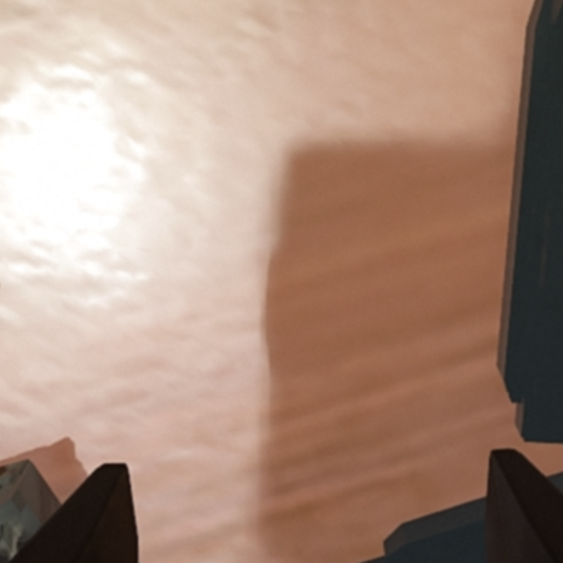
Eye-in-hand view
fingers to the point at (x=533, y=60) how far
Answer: About 7.3 centimeters.
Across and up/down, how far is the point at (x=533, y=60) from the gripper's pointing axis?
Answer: Right by 3.5 centimeters; up by 3.3 centimeters.
